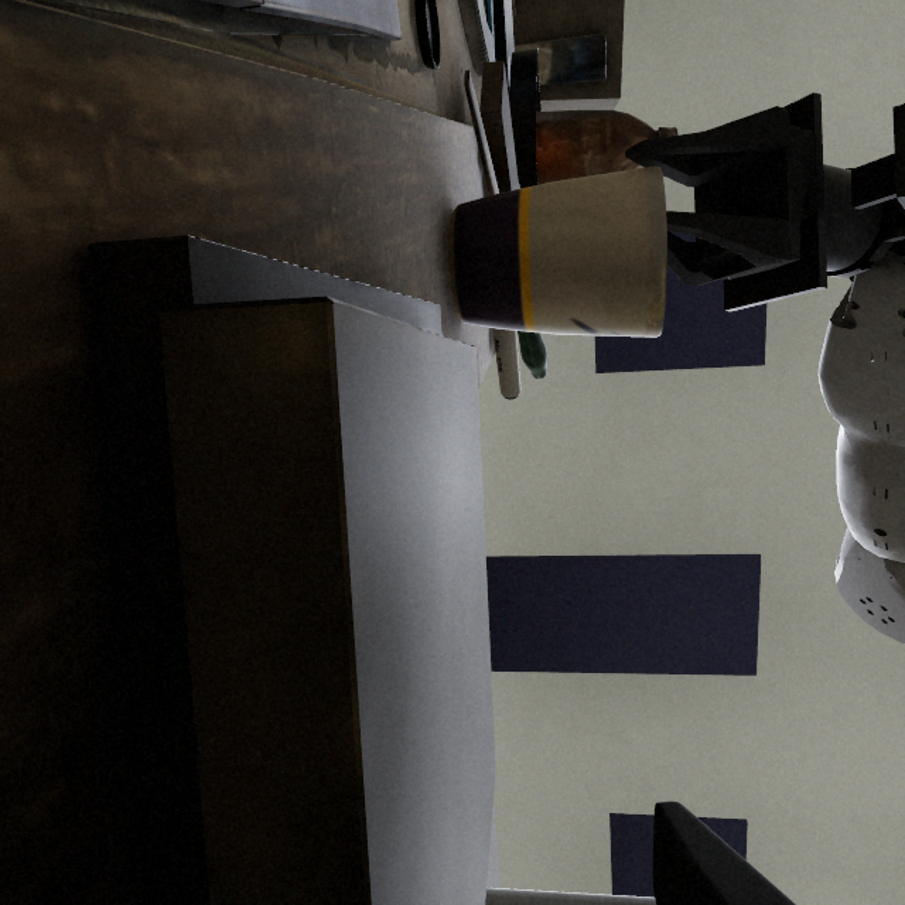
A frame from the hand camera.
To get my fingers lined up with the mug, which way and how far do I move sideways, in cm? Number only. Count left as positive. -5.2
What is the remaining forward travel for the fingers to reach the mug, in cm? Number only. 31.6
